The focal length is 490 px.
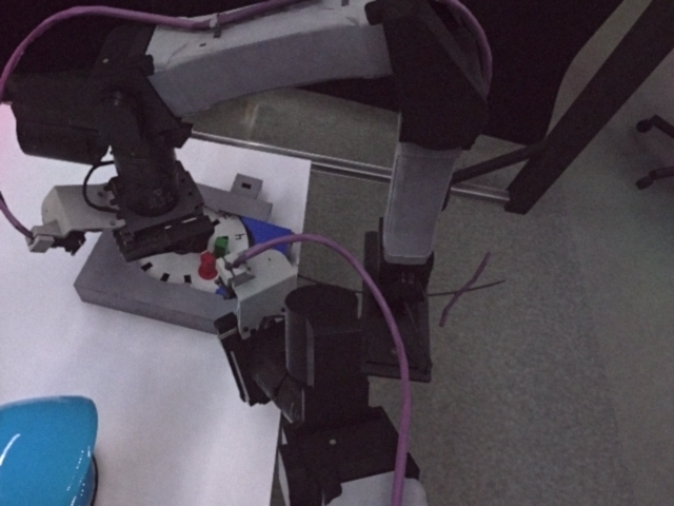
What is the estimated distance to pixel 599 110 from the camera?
1364mm

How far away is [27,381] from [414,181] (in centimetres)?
48.9

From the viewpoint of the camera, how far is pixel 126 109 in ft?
1.218

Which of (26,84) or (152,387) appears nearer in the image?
(26,84)

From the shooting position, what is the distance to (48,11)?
140.0cm

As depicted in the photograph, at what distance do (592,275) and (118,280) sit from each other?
1.590 m

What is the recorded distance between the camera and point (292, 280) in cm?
44.3

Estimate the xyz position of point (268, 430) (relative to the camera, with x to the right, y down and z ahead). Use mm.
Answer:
(-82, 212, 589)

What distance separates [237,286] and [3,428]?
18.6 cm

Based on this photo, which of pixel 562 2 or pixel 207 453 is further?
pixel 562 2

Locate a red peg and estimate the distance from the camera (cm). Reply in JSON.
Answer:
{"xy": [204, 271], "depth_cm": 62.8}

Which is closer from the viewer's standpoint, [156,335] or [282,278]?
[282,278]

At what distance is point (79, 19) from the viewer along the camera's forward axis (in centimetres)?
144.9

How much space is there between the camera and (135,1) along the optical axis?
1.358 meters

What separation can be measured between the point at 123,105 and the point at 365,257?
441mm

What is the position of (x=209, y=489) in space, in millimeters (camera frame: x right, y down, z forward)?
(-141, 261, 545)

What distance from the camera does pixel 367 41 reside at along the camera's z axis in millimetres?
333

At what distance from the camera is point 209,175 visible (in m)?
0.766
